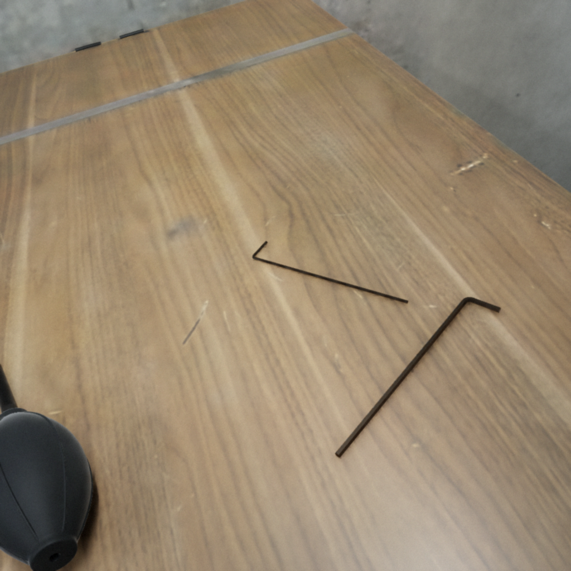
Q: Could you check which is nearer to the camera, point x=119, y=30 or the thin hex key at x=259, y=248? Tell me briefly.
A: Going with the thin hex key at x=259, y=248.
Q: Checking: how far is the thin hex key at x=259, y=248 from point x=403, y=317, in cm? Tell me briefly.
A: Approximately 12.0 cm.
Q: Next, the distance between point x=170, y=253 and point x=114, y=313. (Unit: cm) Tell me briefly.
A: It comes to 6.4 cm.
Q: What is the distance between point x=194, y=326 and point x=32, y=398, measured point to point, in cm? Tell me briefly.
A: ~10.6 cm
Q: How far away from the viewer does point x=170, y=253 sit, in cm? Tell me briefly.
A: Depth: 41.1 cm.
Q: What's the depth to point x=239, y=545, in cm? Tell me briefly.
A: I'd say 25.0 cm.
